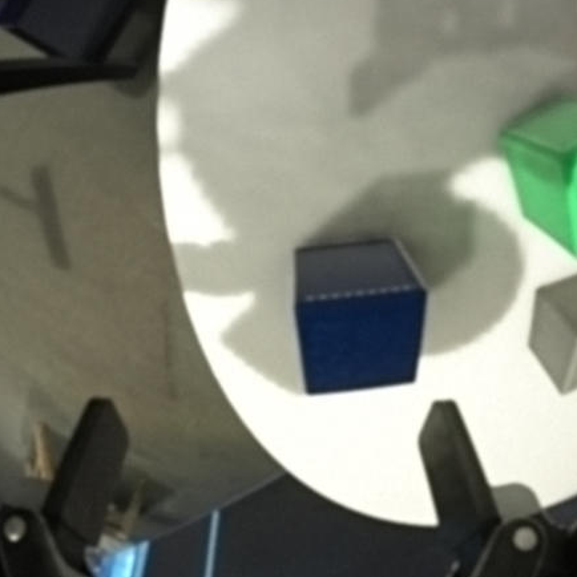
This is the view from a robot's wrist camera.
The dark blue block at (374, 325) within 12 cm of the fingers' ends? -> yep
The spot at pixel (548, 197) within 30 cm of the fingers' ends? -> yep
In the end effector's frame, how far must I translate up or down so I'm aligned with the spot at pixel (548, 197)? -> 4.5 cm up
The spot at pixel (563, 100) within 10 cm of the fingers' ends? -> nope
